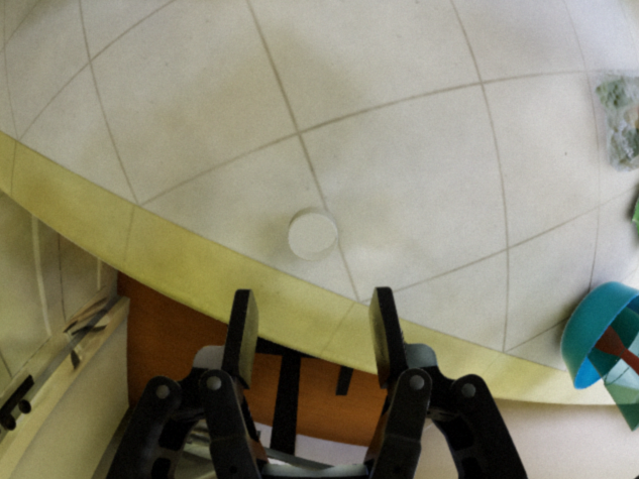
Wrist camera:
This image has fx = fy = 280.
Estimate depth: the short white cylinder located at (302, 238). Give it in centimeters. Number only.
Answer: 14.4
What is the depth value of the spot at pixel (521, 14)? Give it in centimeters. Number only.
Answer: 10.2
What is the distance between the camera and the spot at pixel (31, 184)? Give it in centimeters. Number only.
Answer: 13.9
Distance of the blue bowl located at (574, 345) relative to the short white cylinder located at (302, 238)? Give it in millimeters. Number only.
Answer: 256
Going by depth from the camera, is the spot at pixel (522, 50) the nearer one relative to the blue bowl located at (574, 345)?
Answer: yes
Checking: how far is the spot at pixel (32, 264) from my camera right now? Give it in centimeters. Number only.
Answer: 53.8
